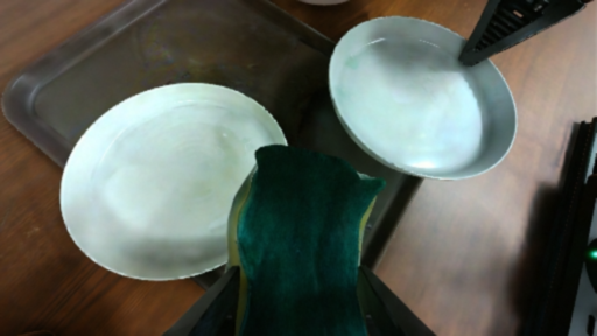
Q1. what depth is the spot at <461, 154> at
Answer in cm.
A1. Around 19.5 centimetres.

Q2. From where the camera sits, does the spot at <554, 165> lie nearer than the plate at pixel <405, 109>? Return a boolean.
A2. False

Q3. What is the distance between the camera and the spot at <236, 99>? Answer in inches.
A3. Around 8.8 inches.

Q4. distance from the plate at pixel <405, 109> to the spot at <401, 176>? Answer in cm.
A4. Around 7.2 centimetres.

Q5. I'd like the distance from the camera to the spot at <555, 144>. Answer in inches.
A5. Around 10.2 inches.

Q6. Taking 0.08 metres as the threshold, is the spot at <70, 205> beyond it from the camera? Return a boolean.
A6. True

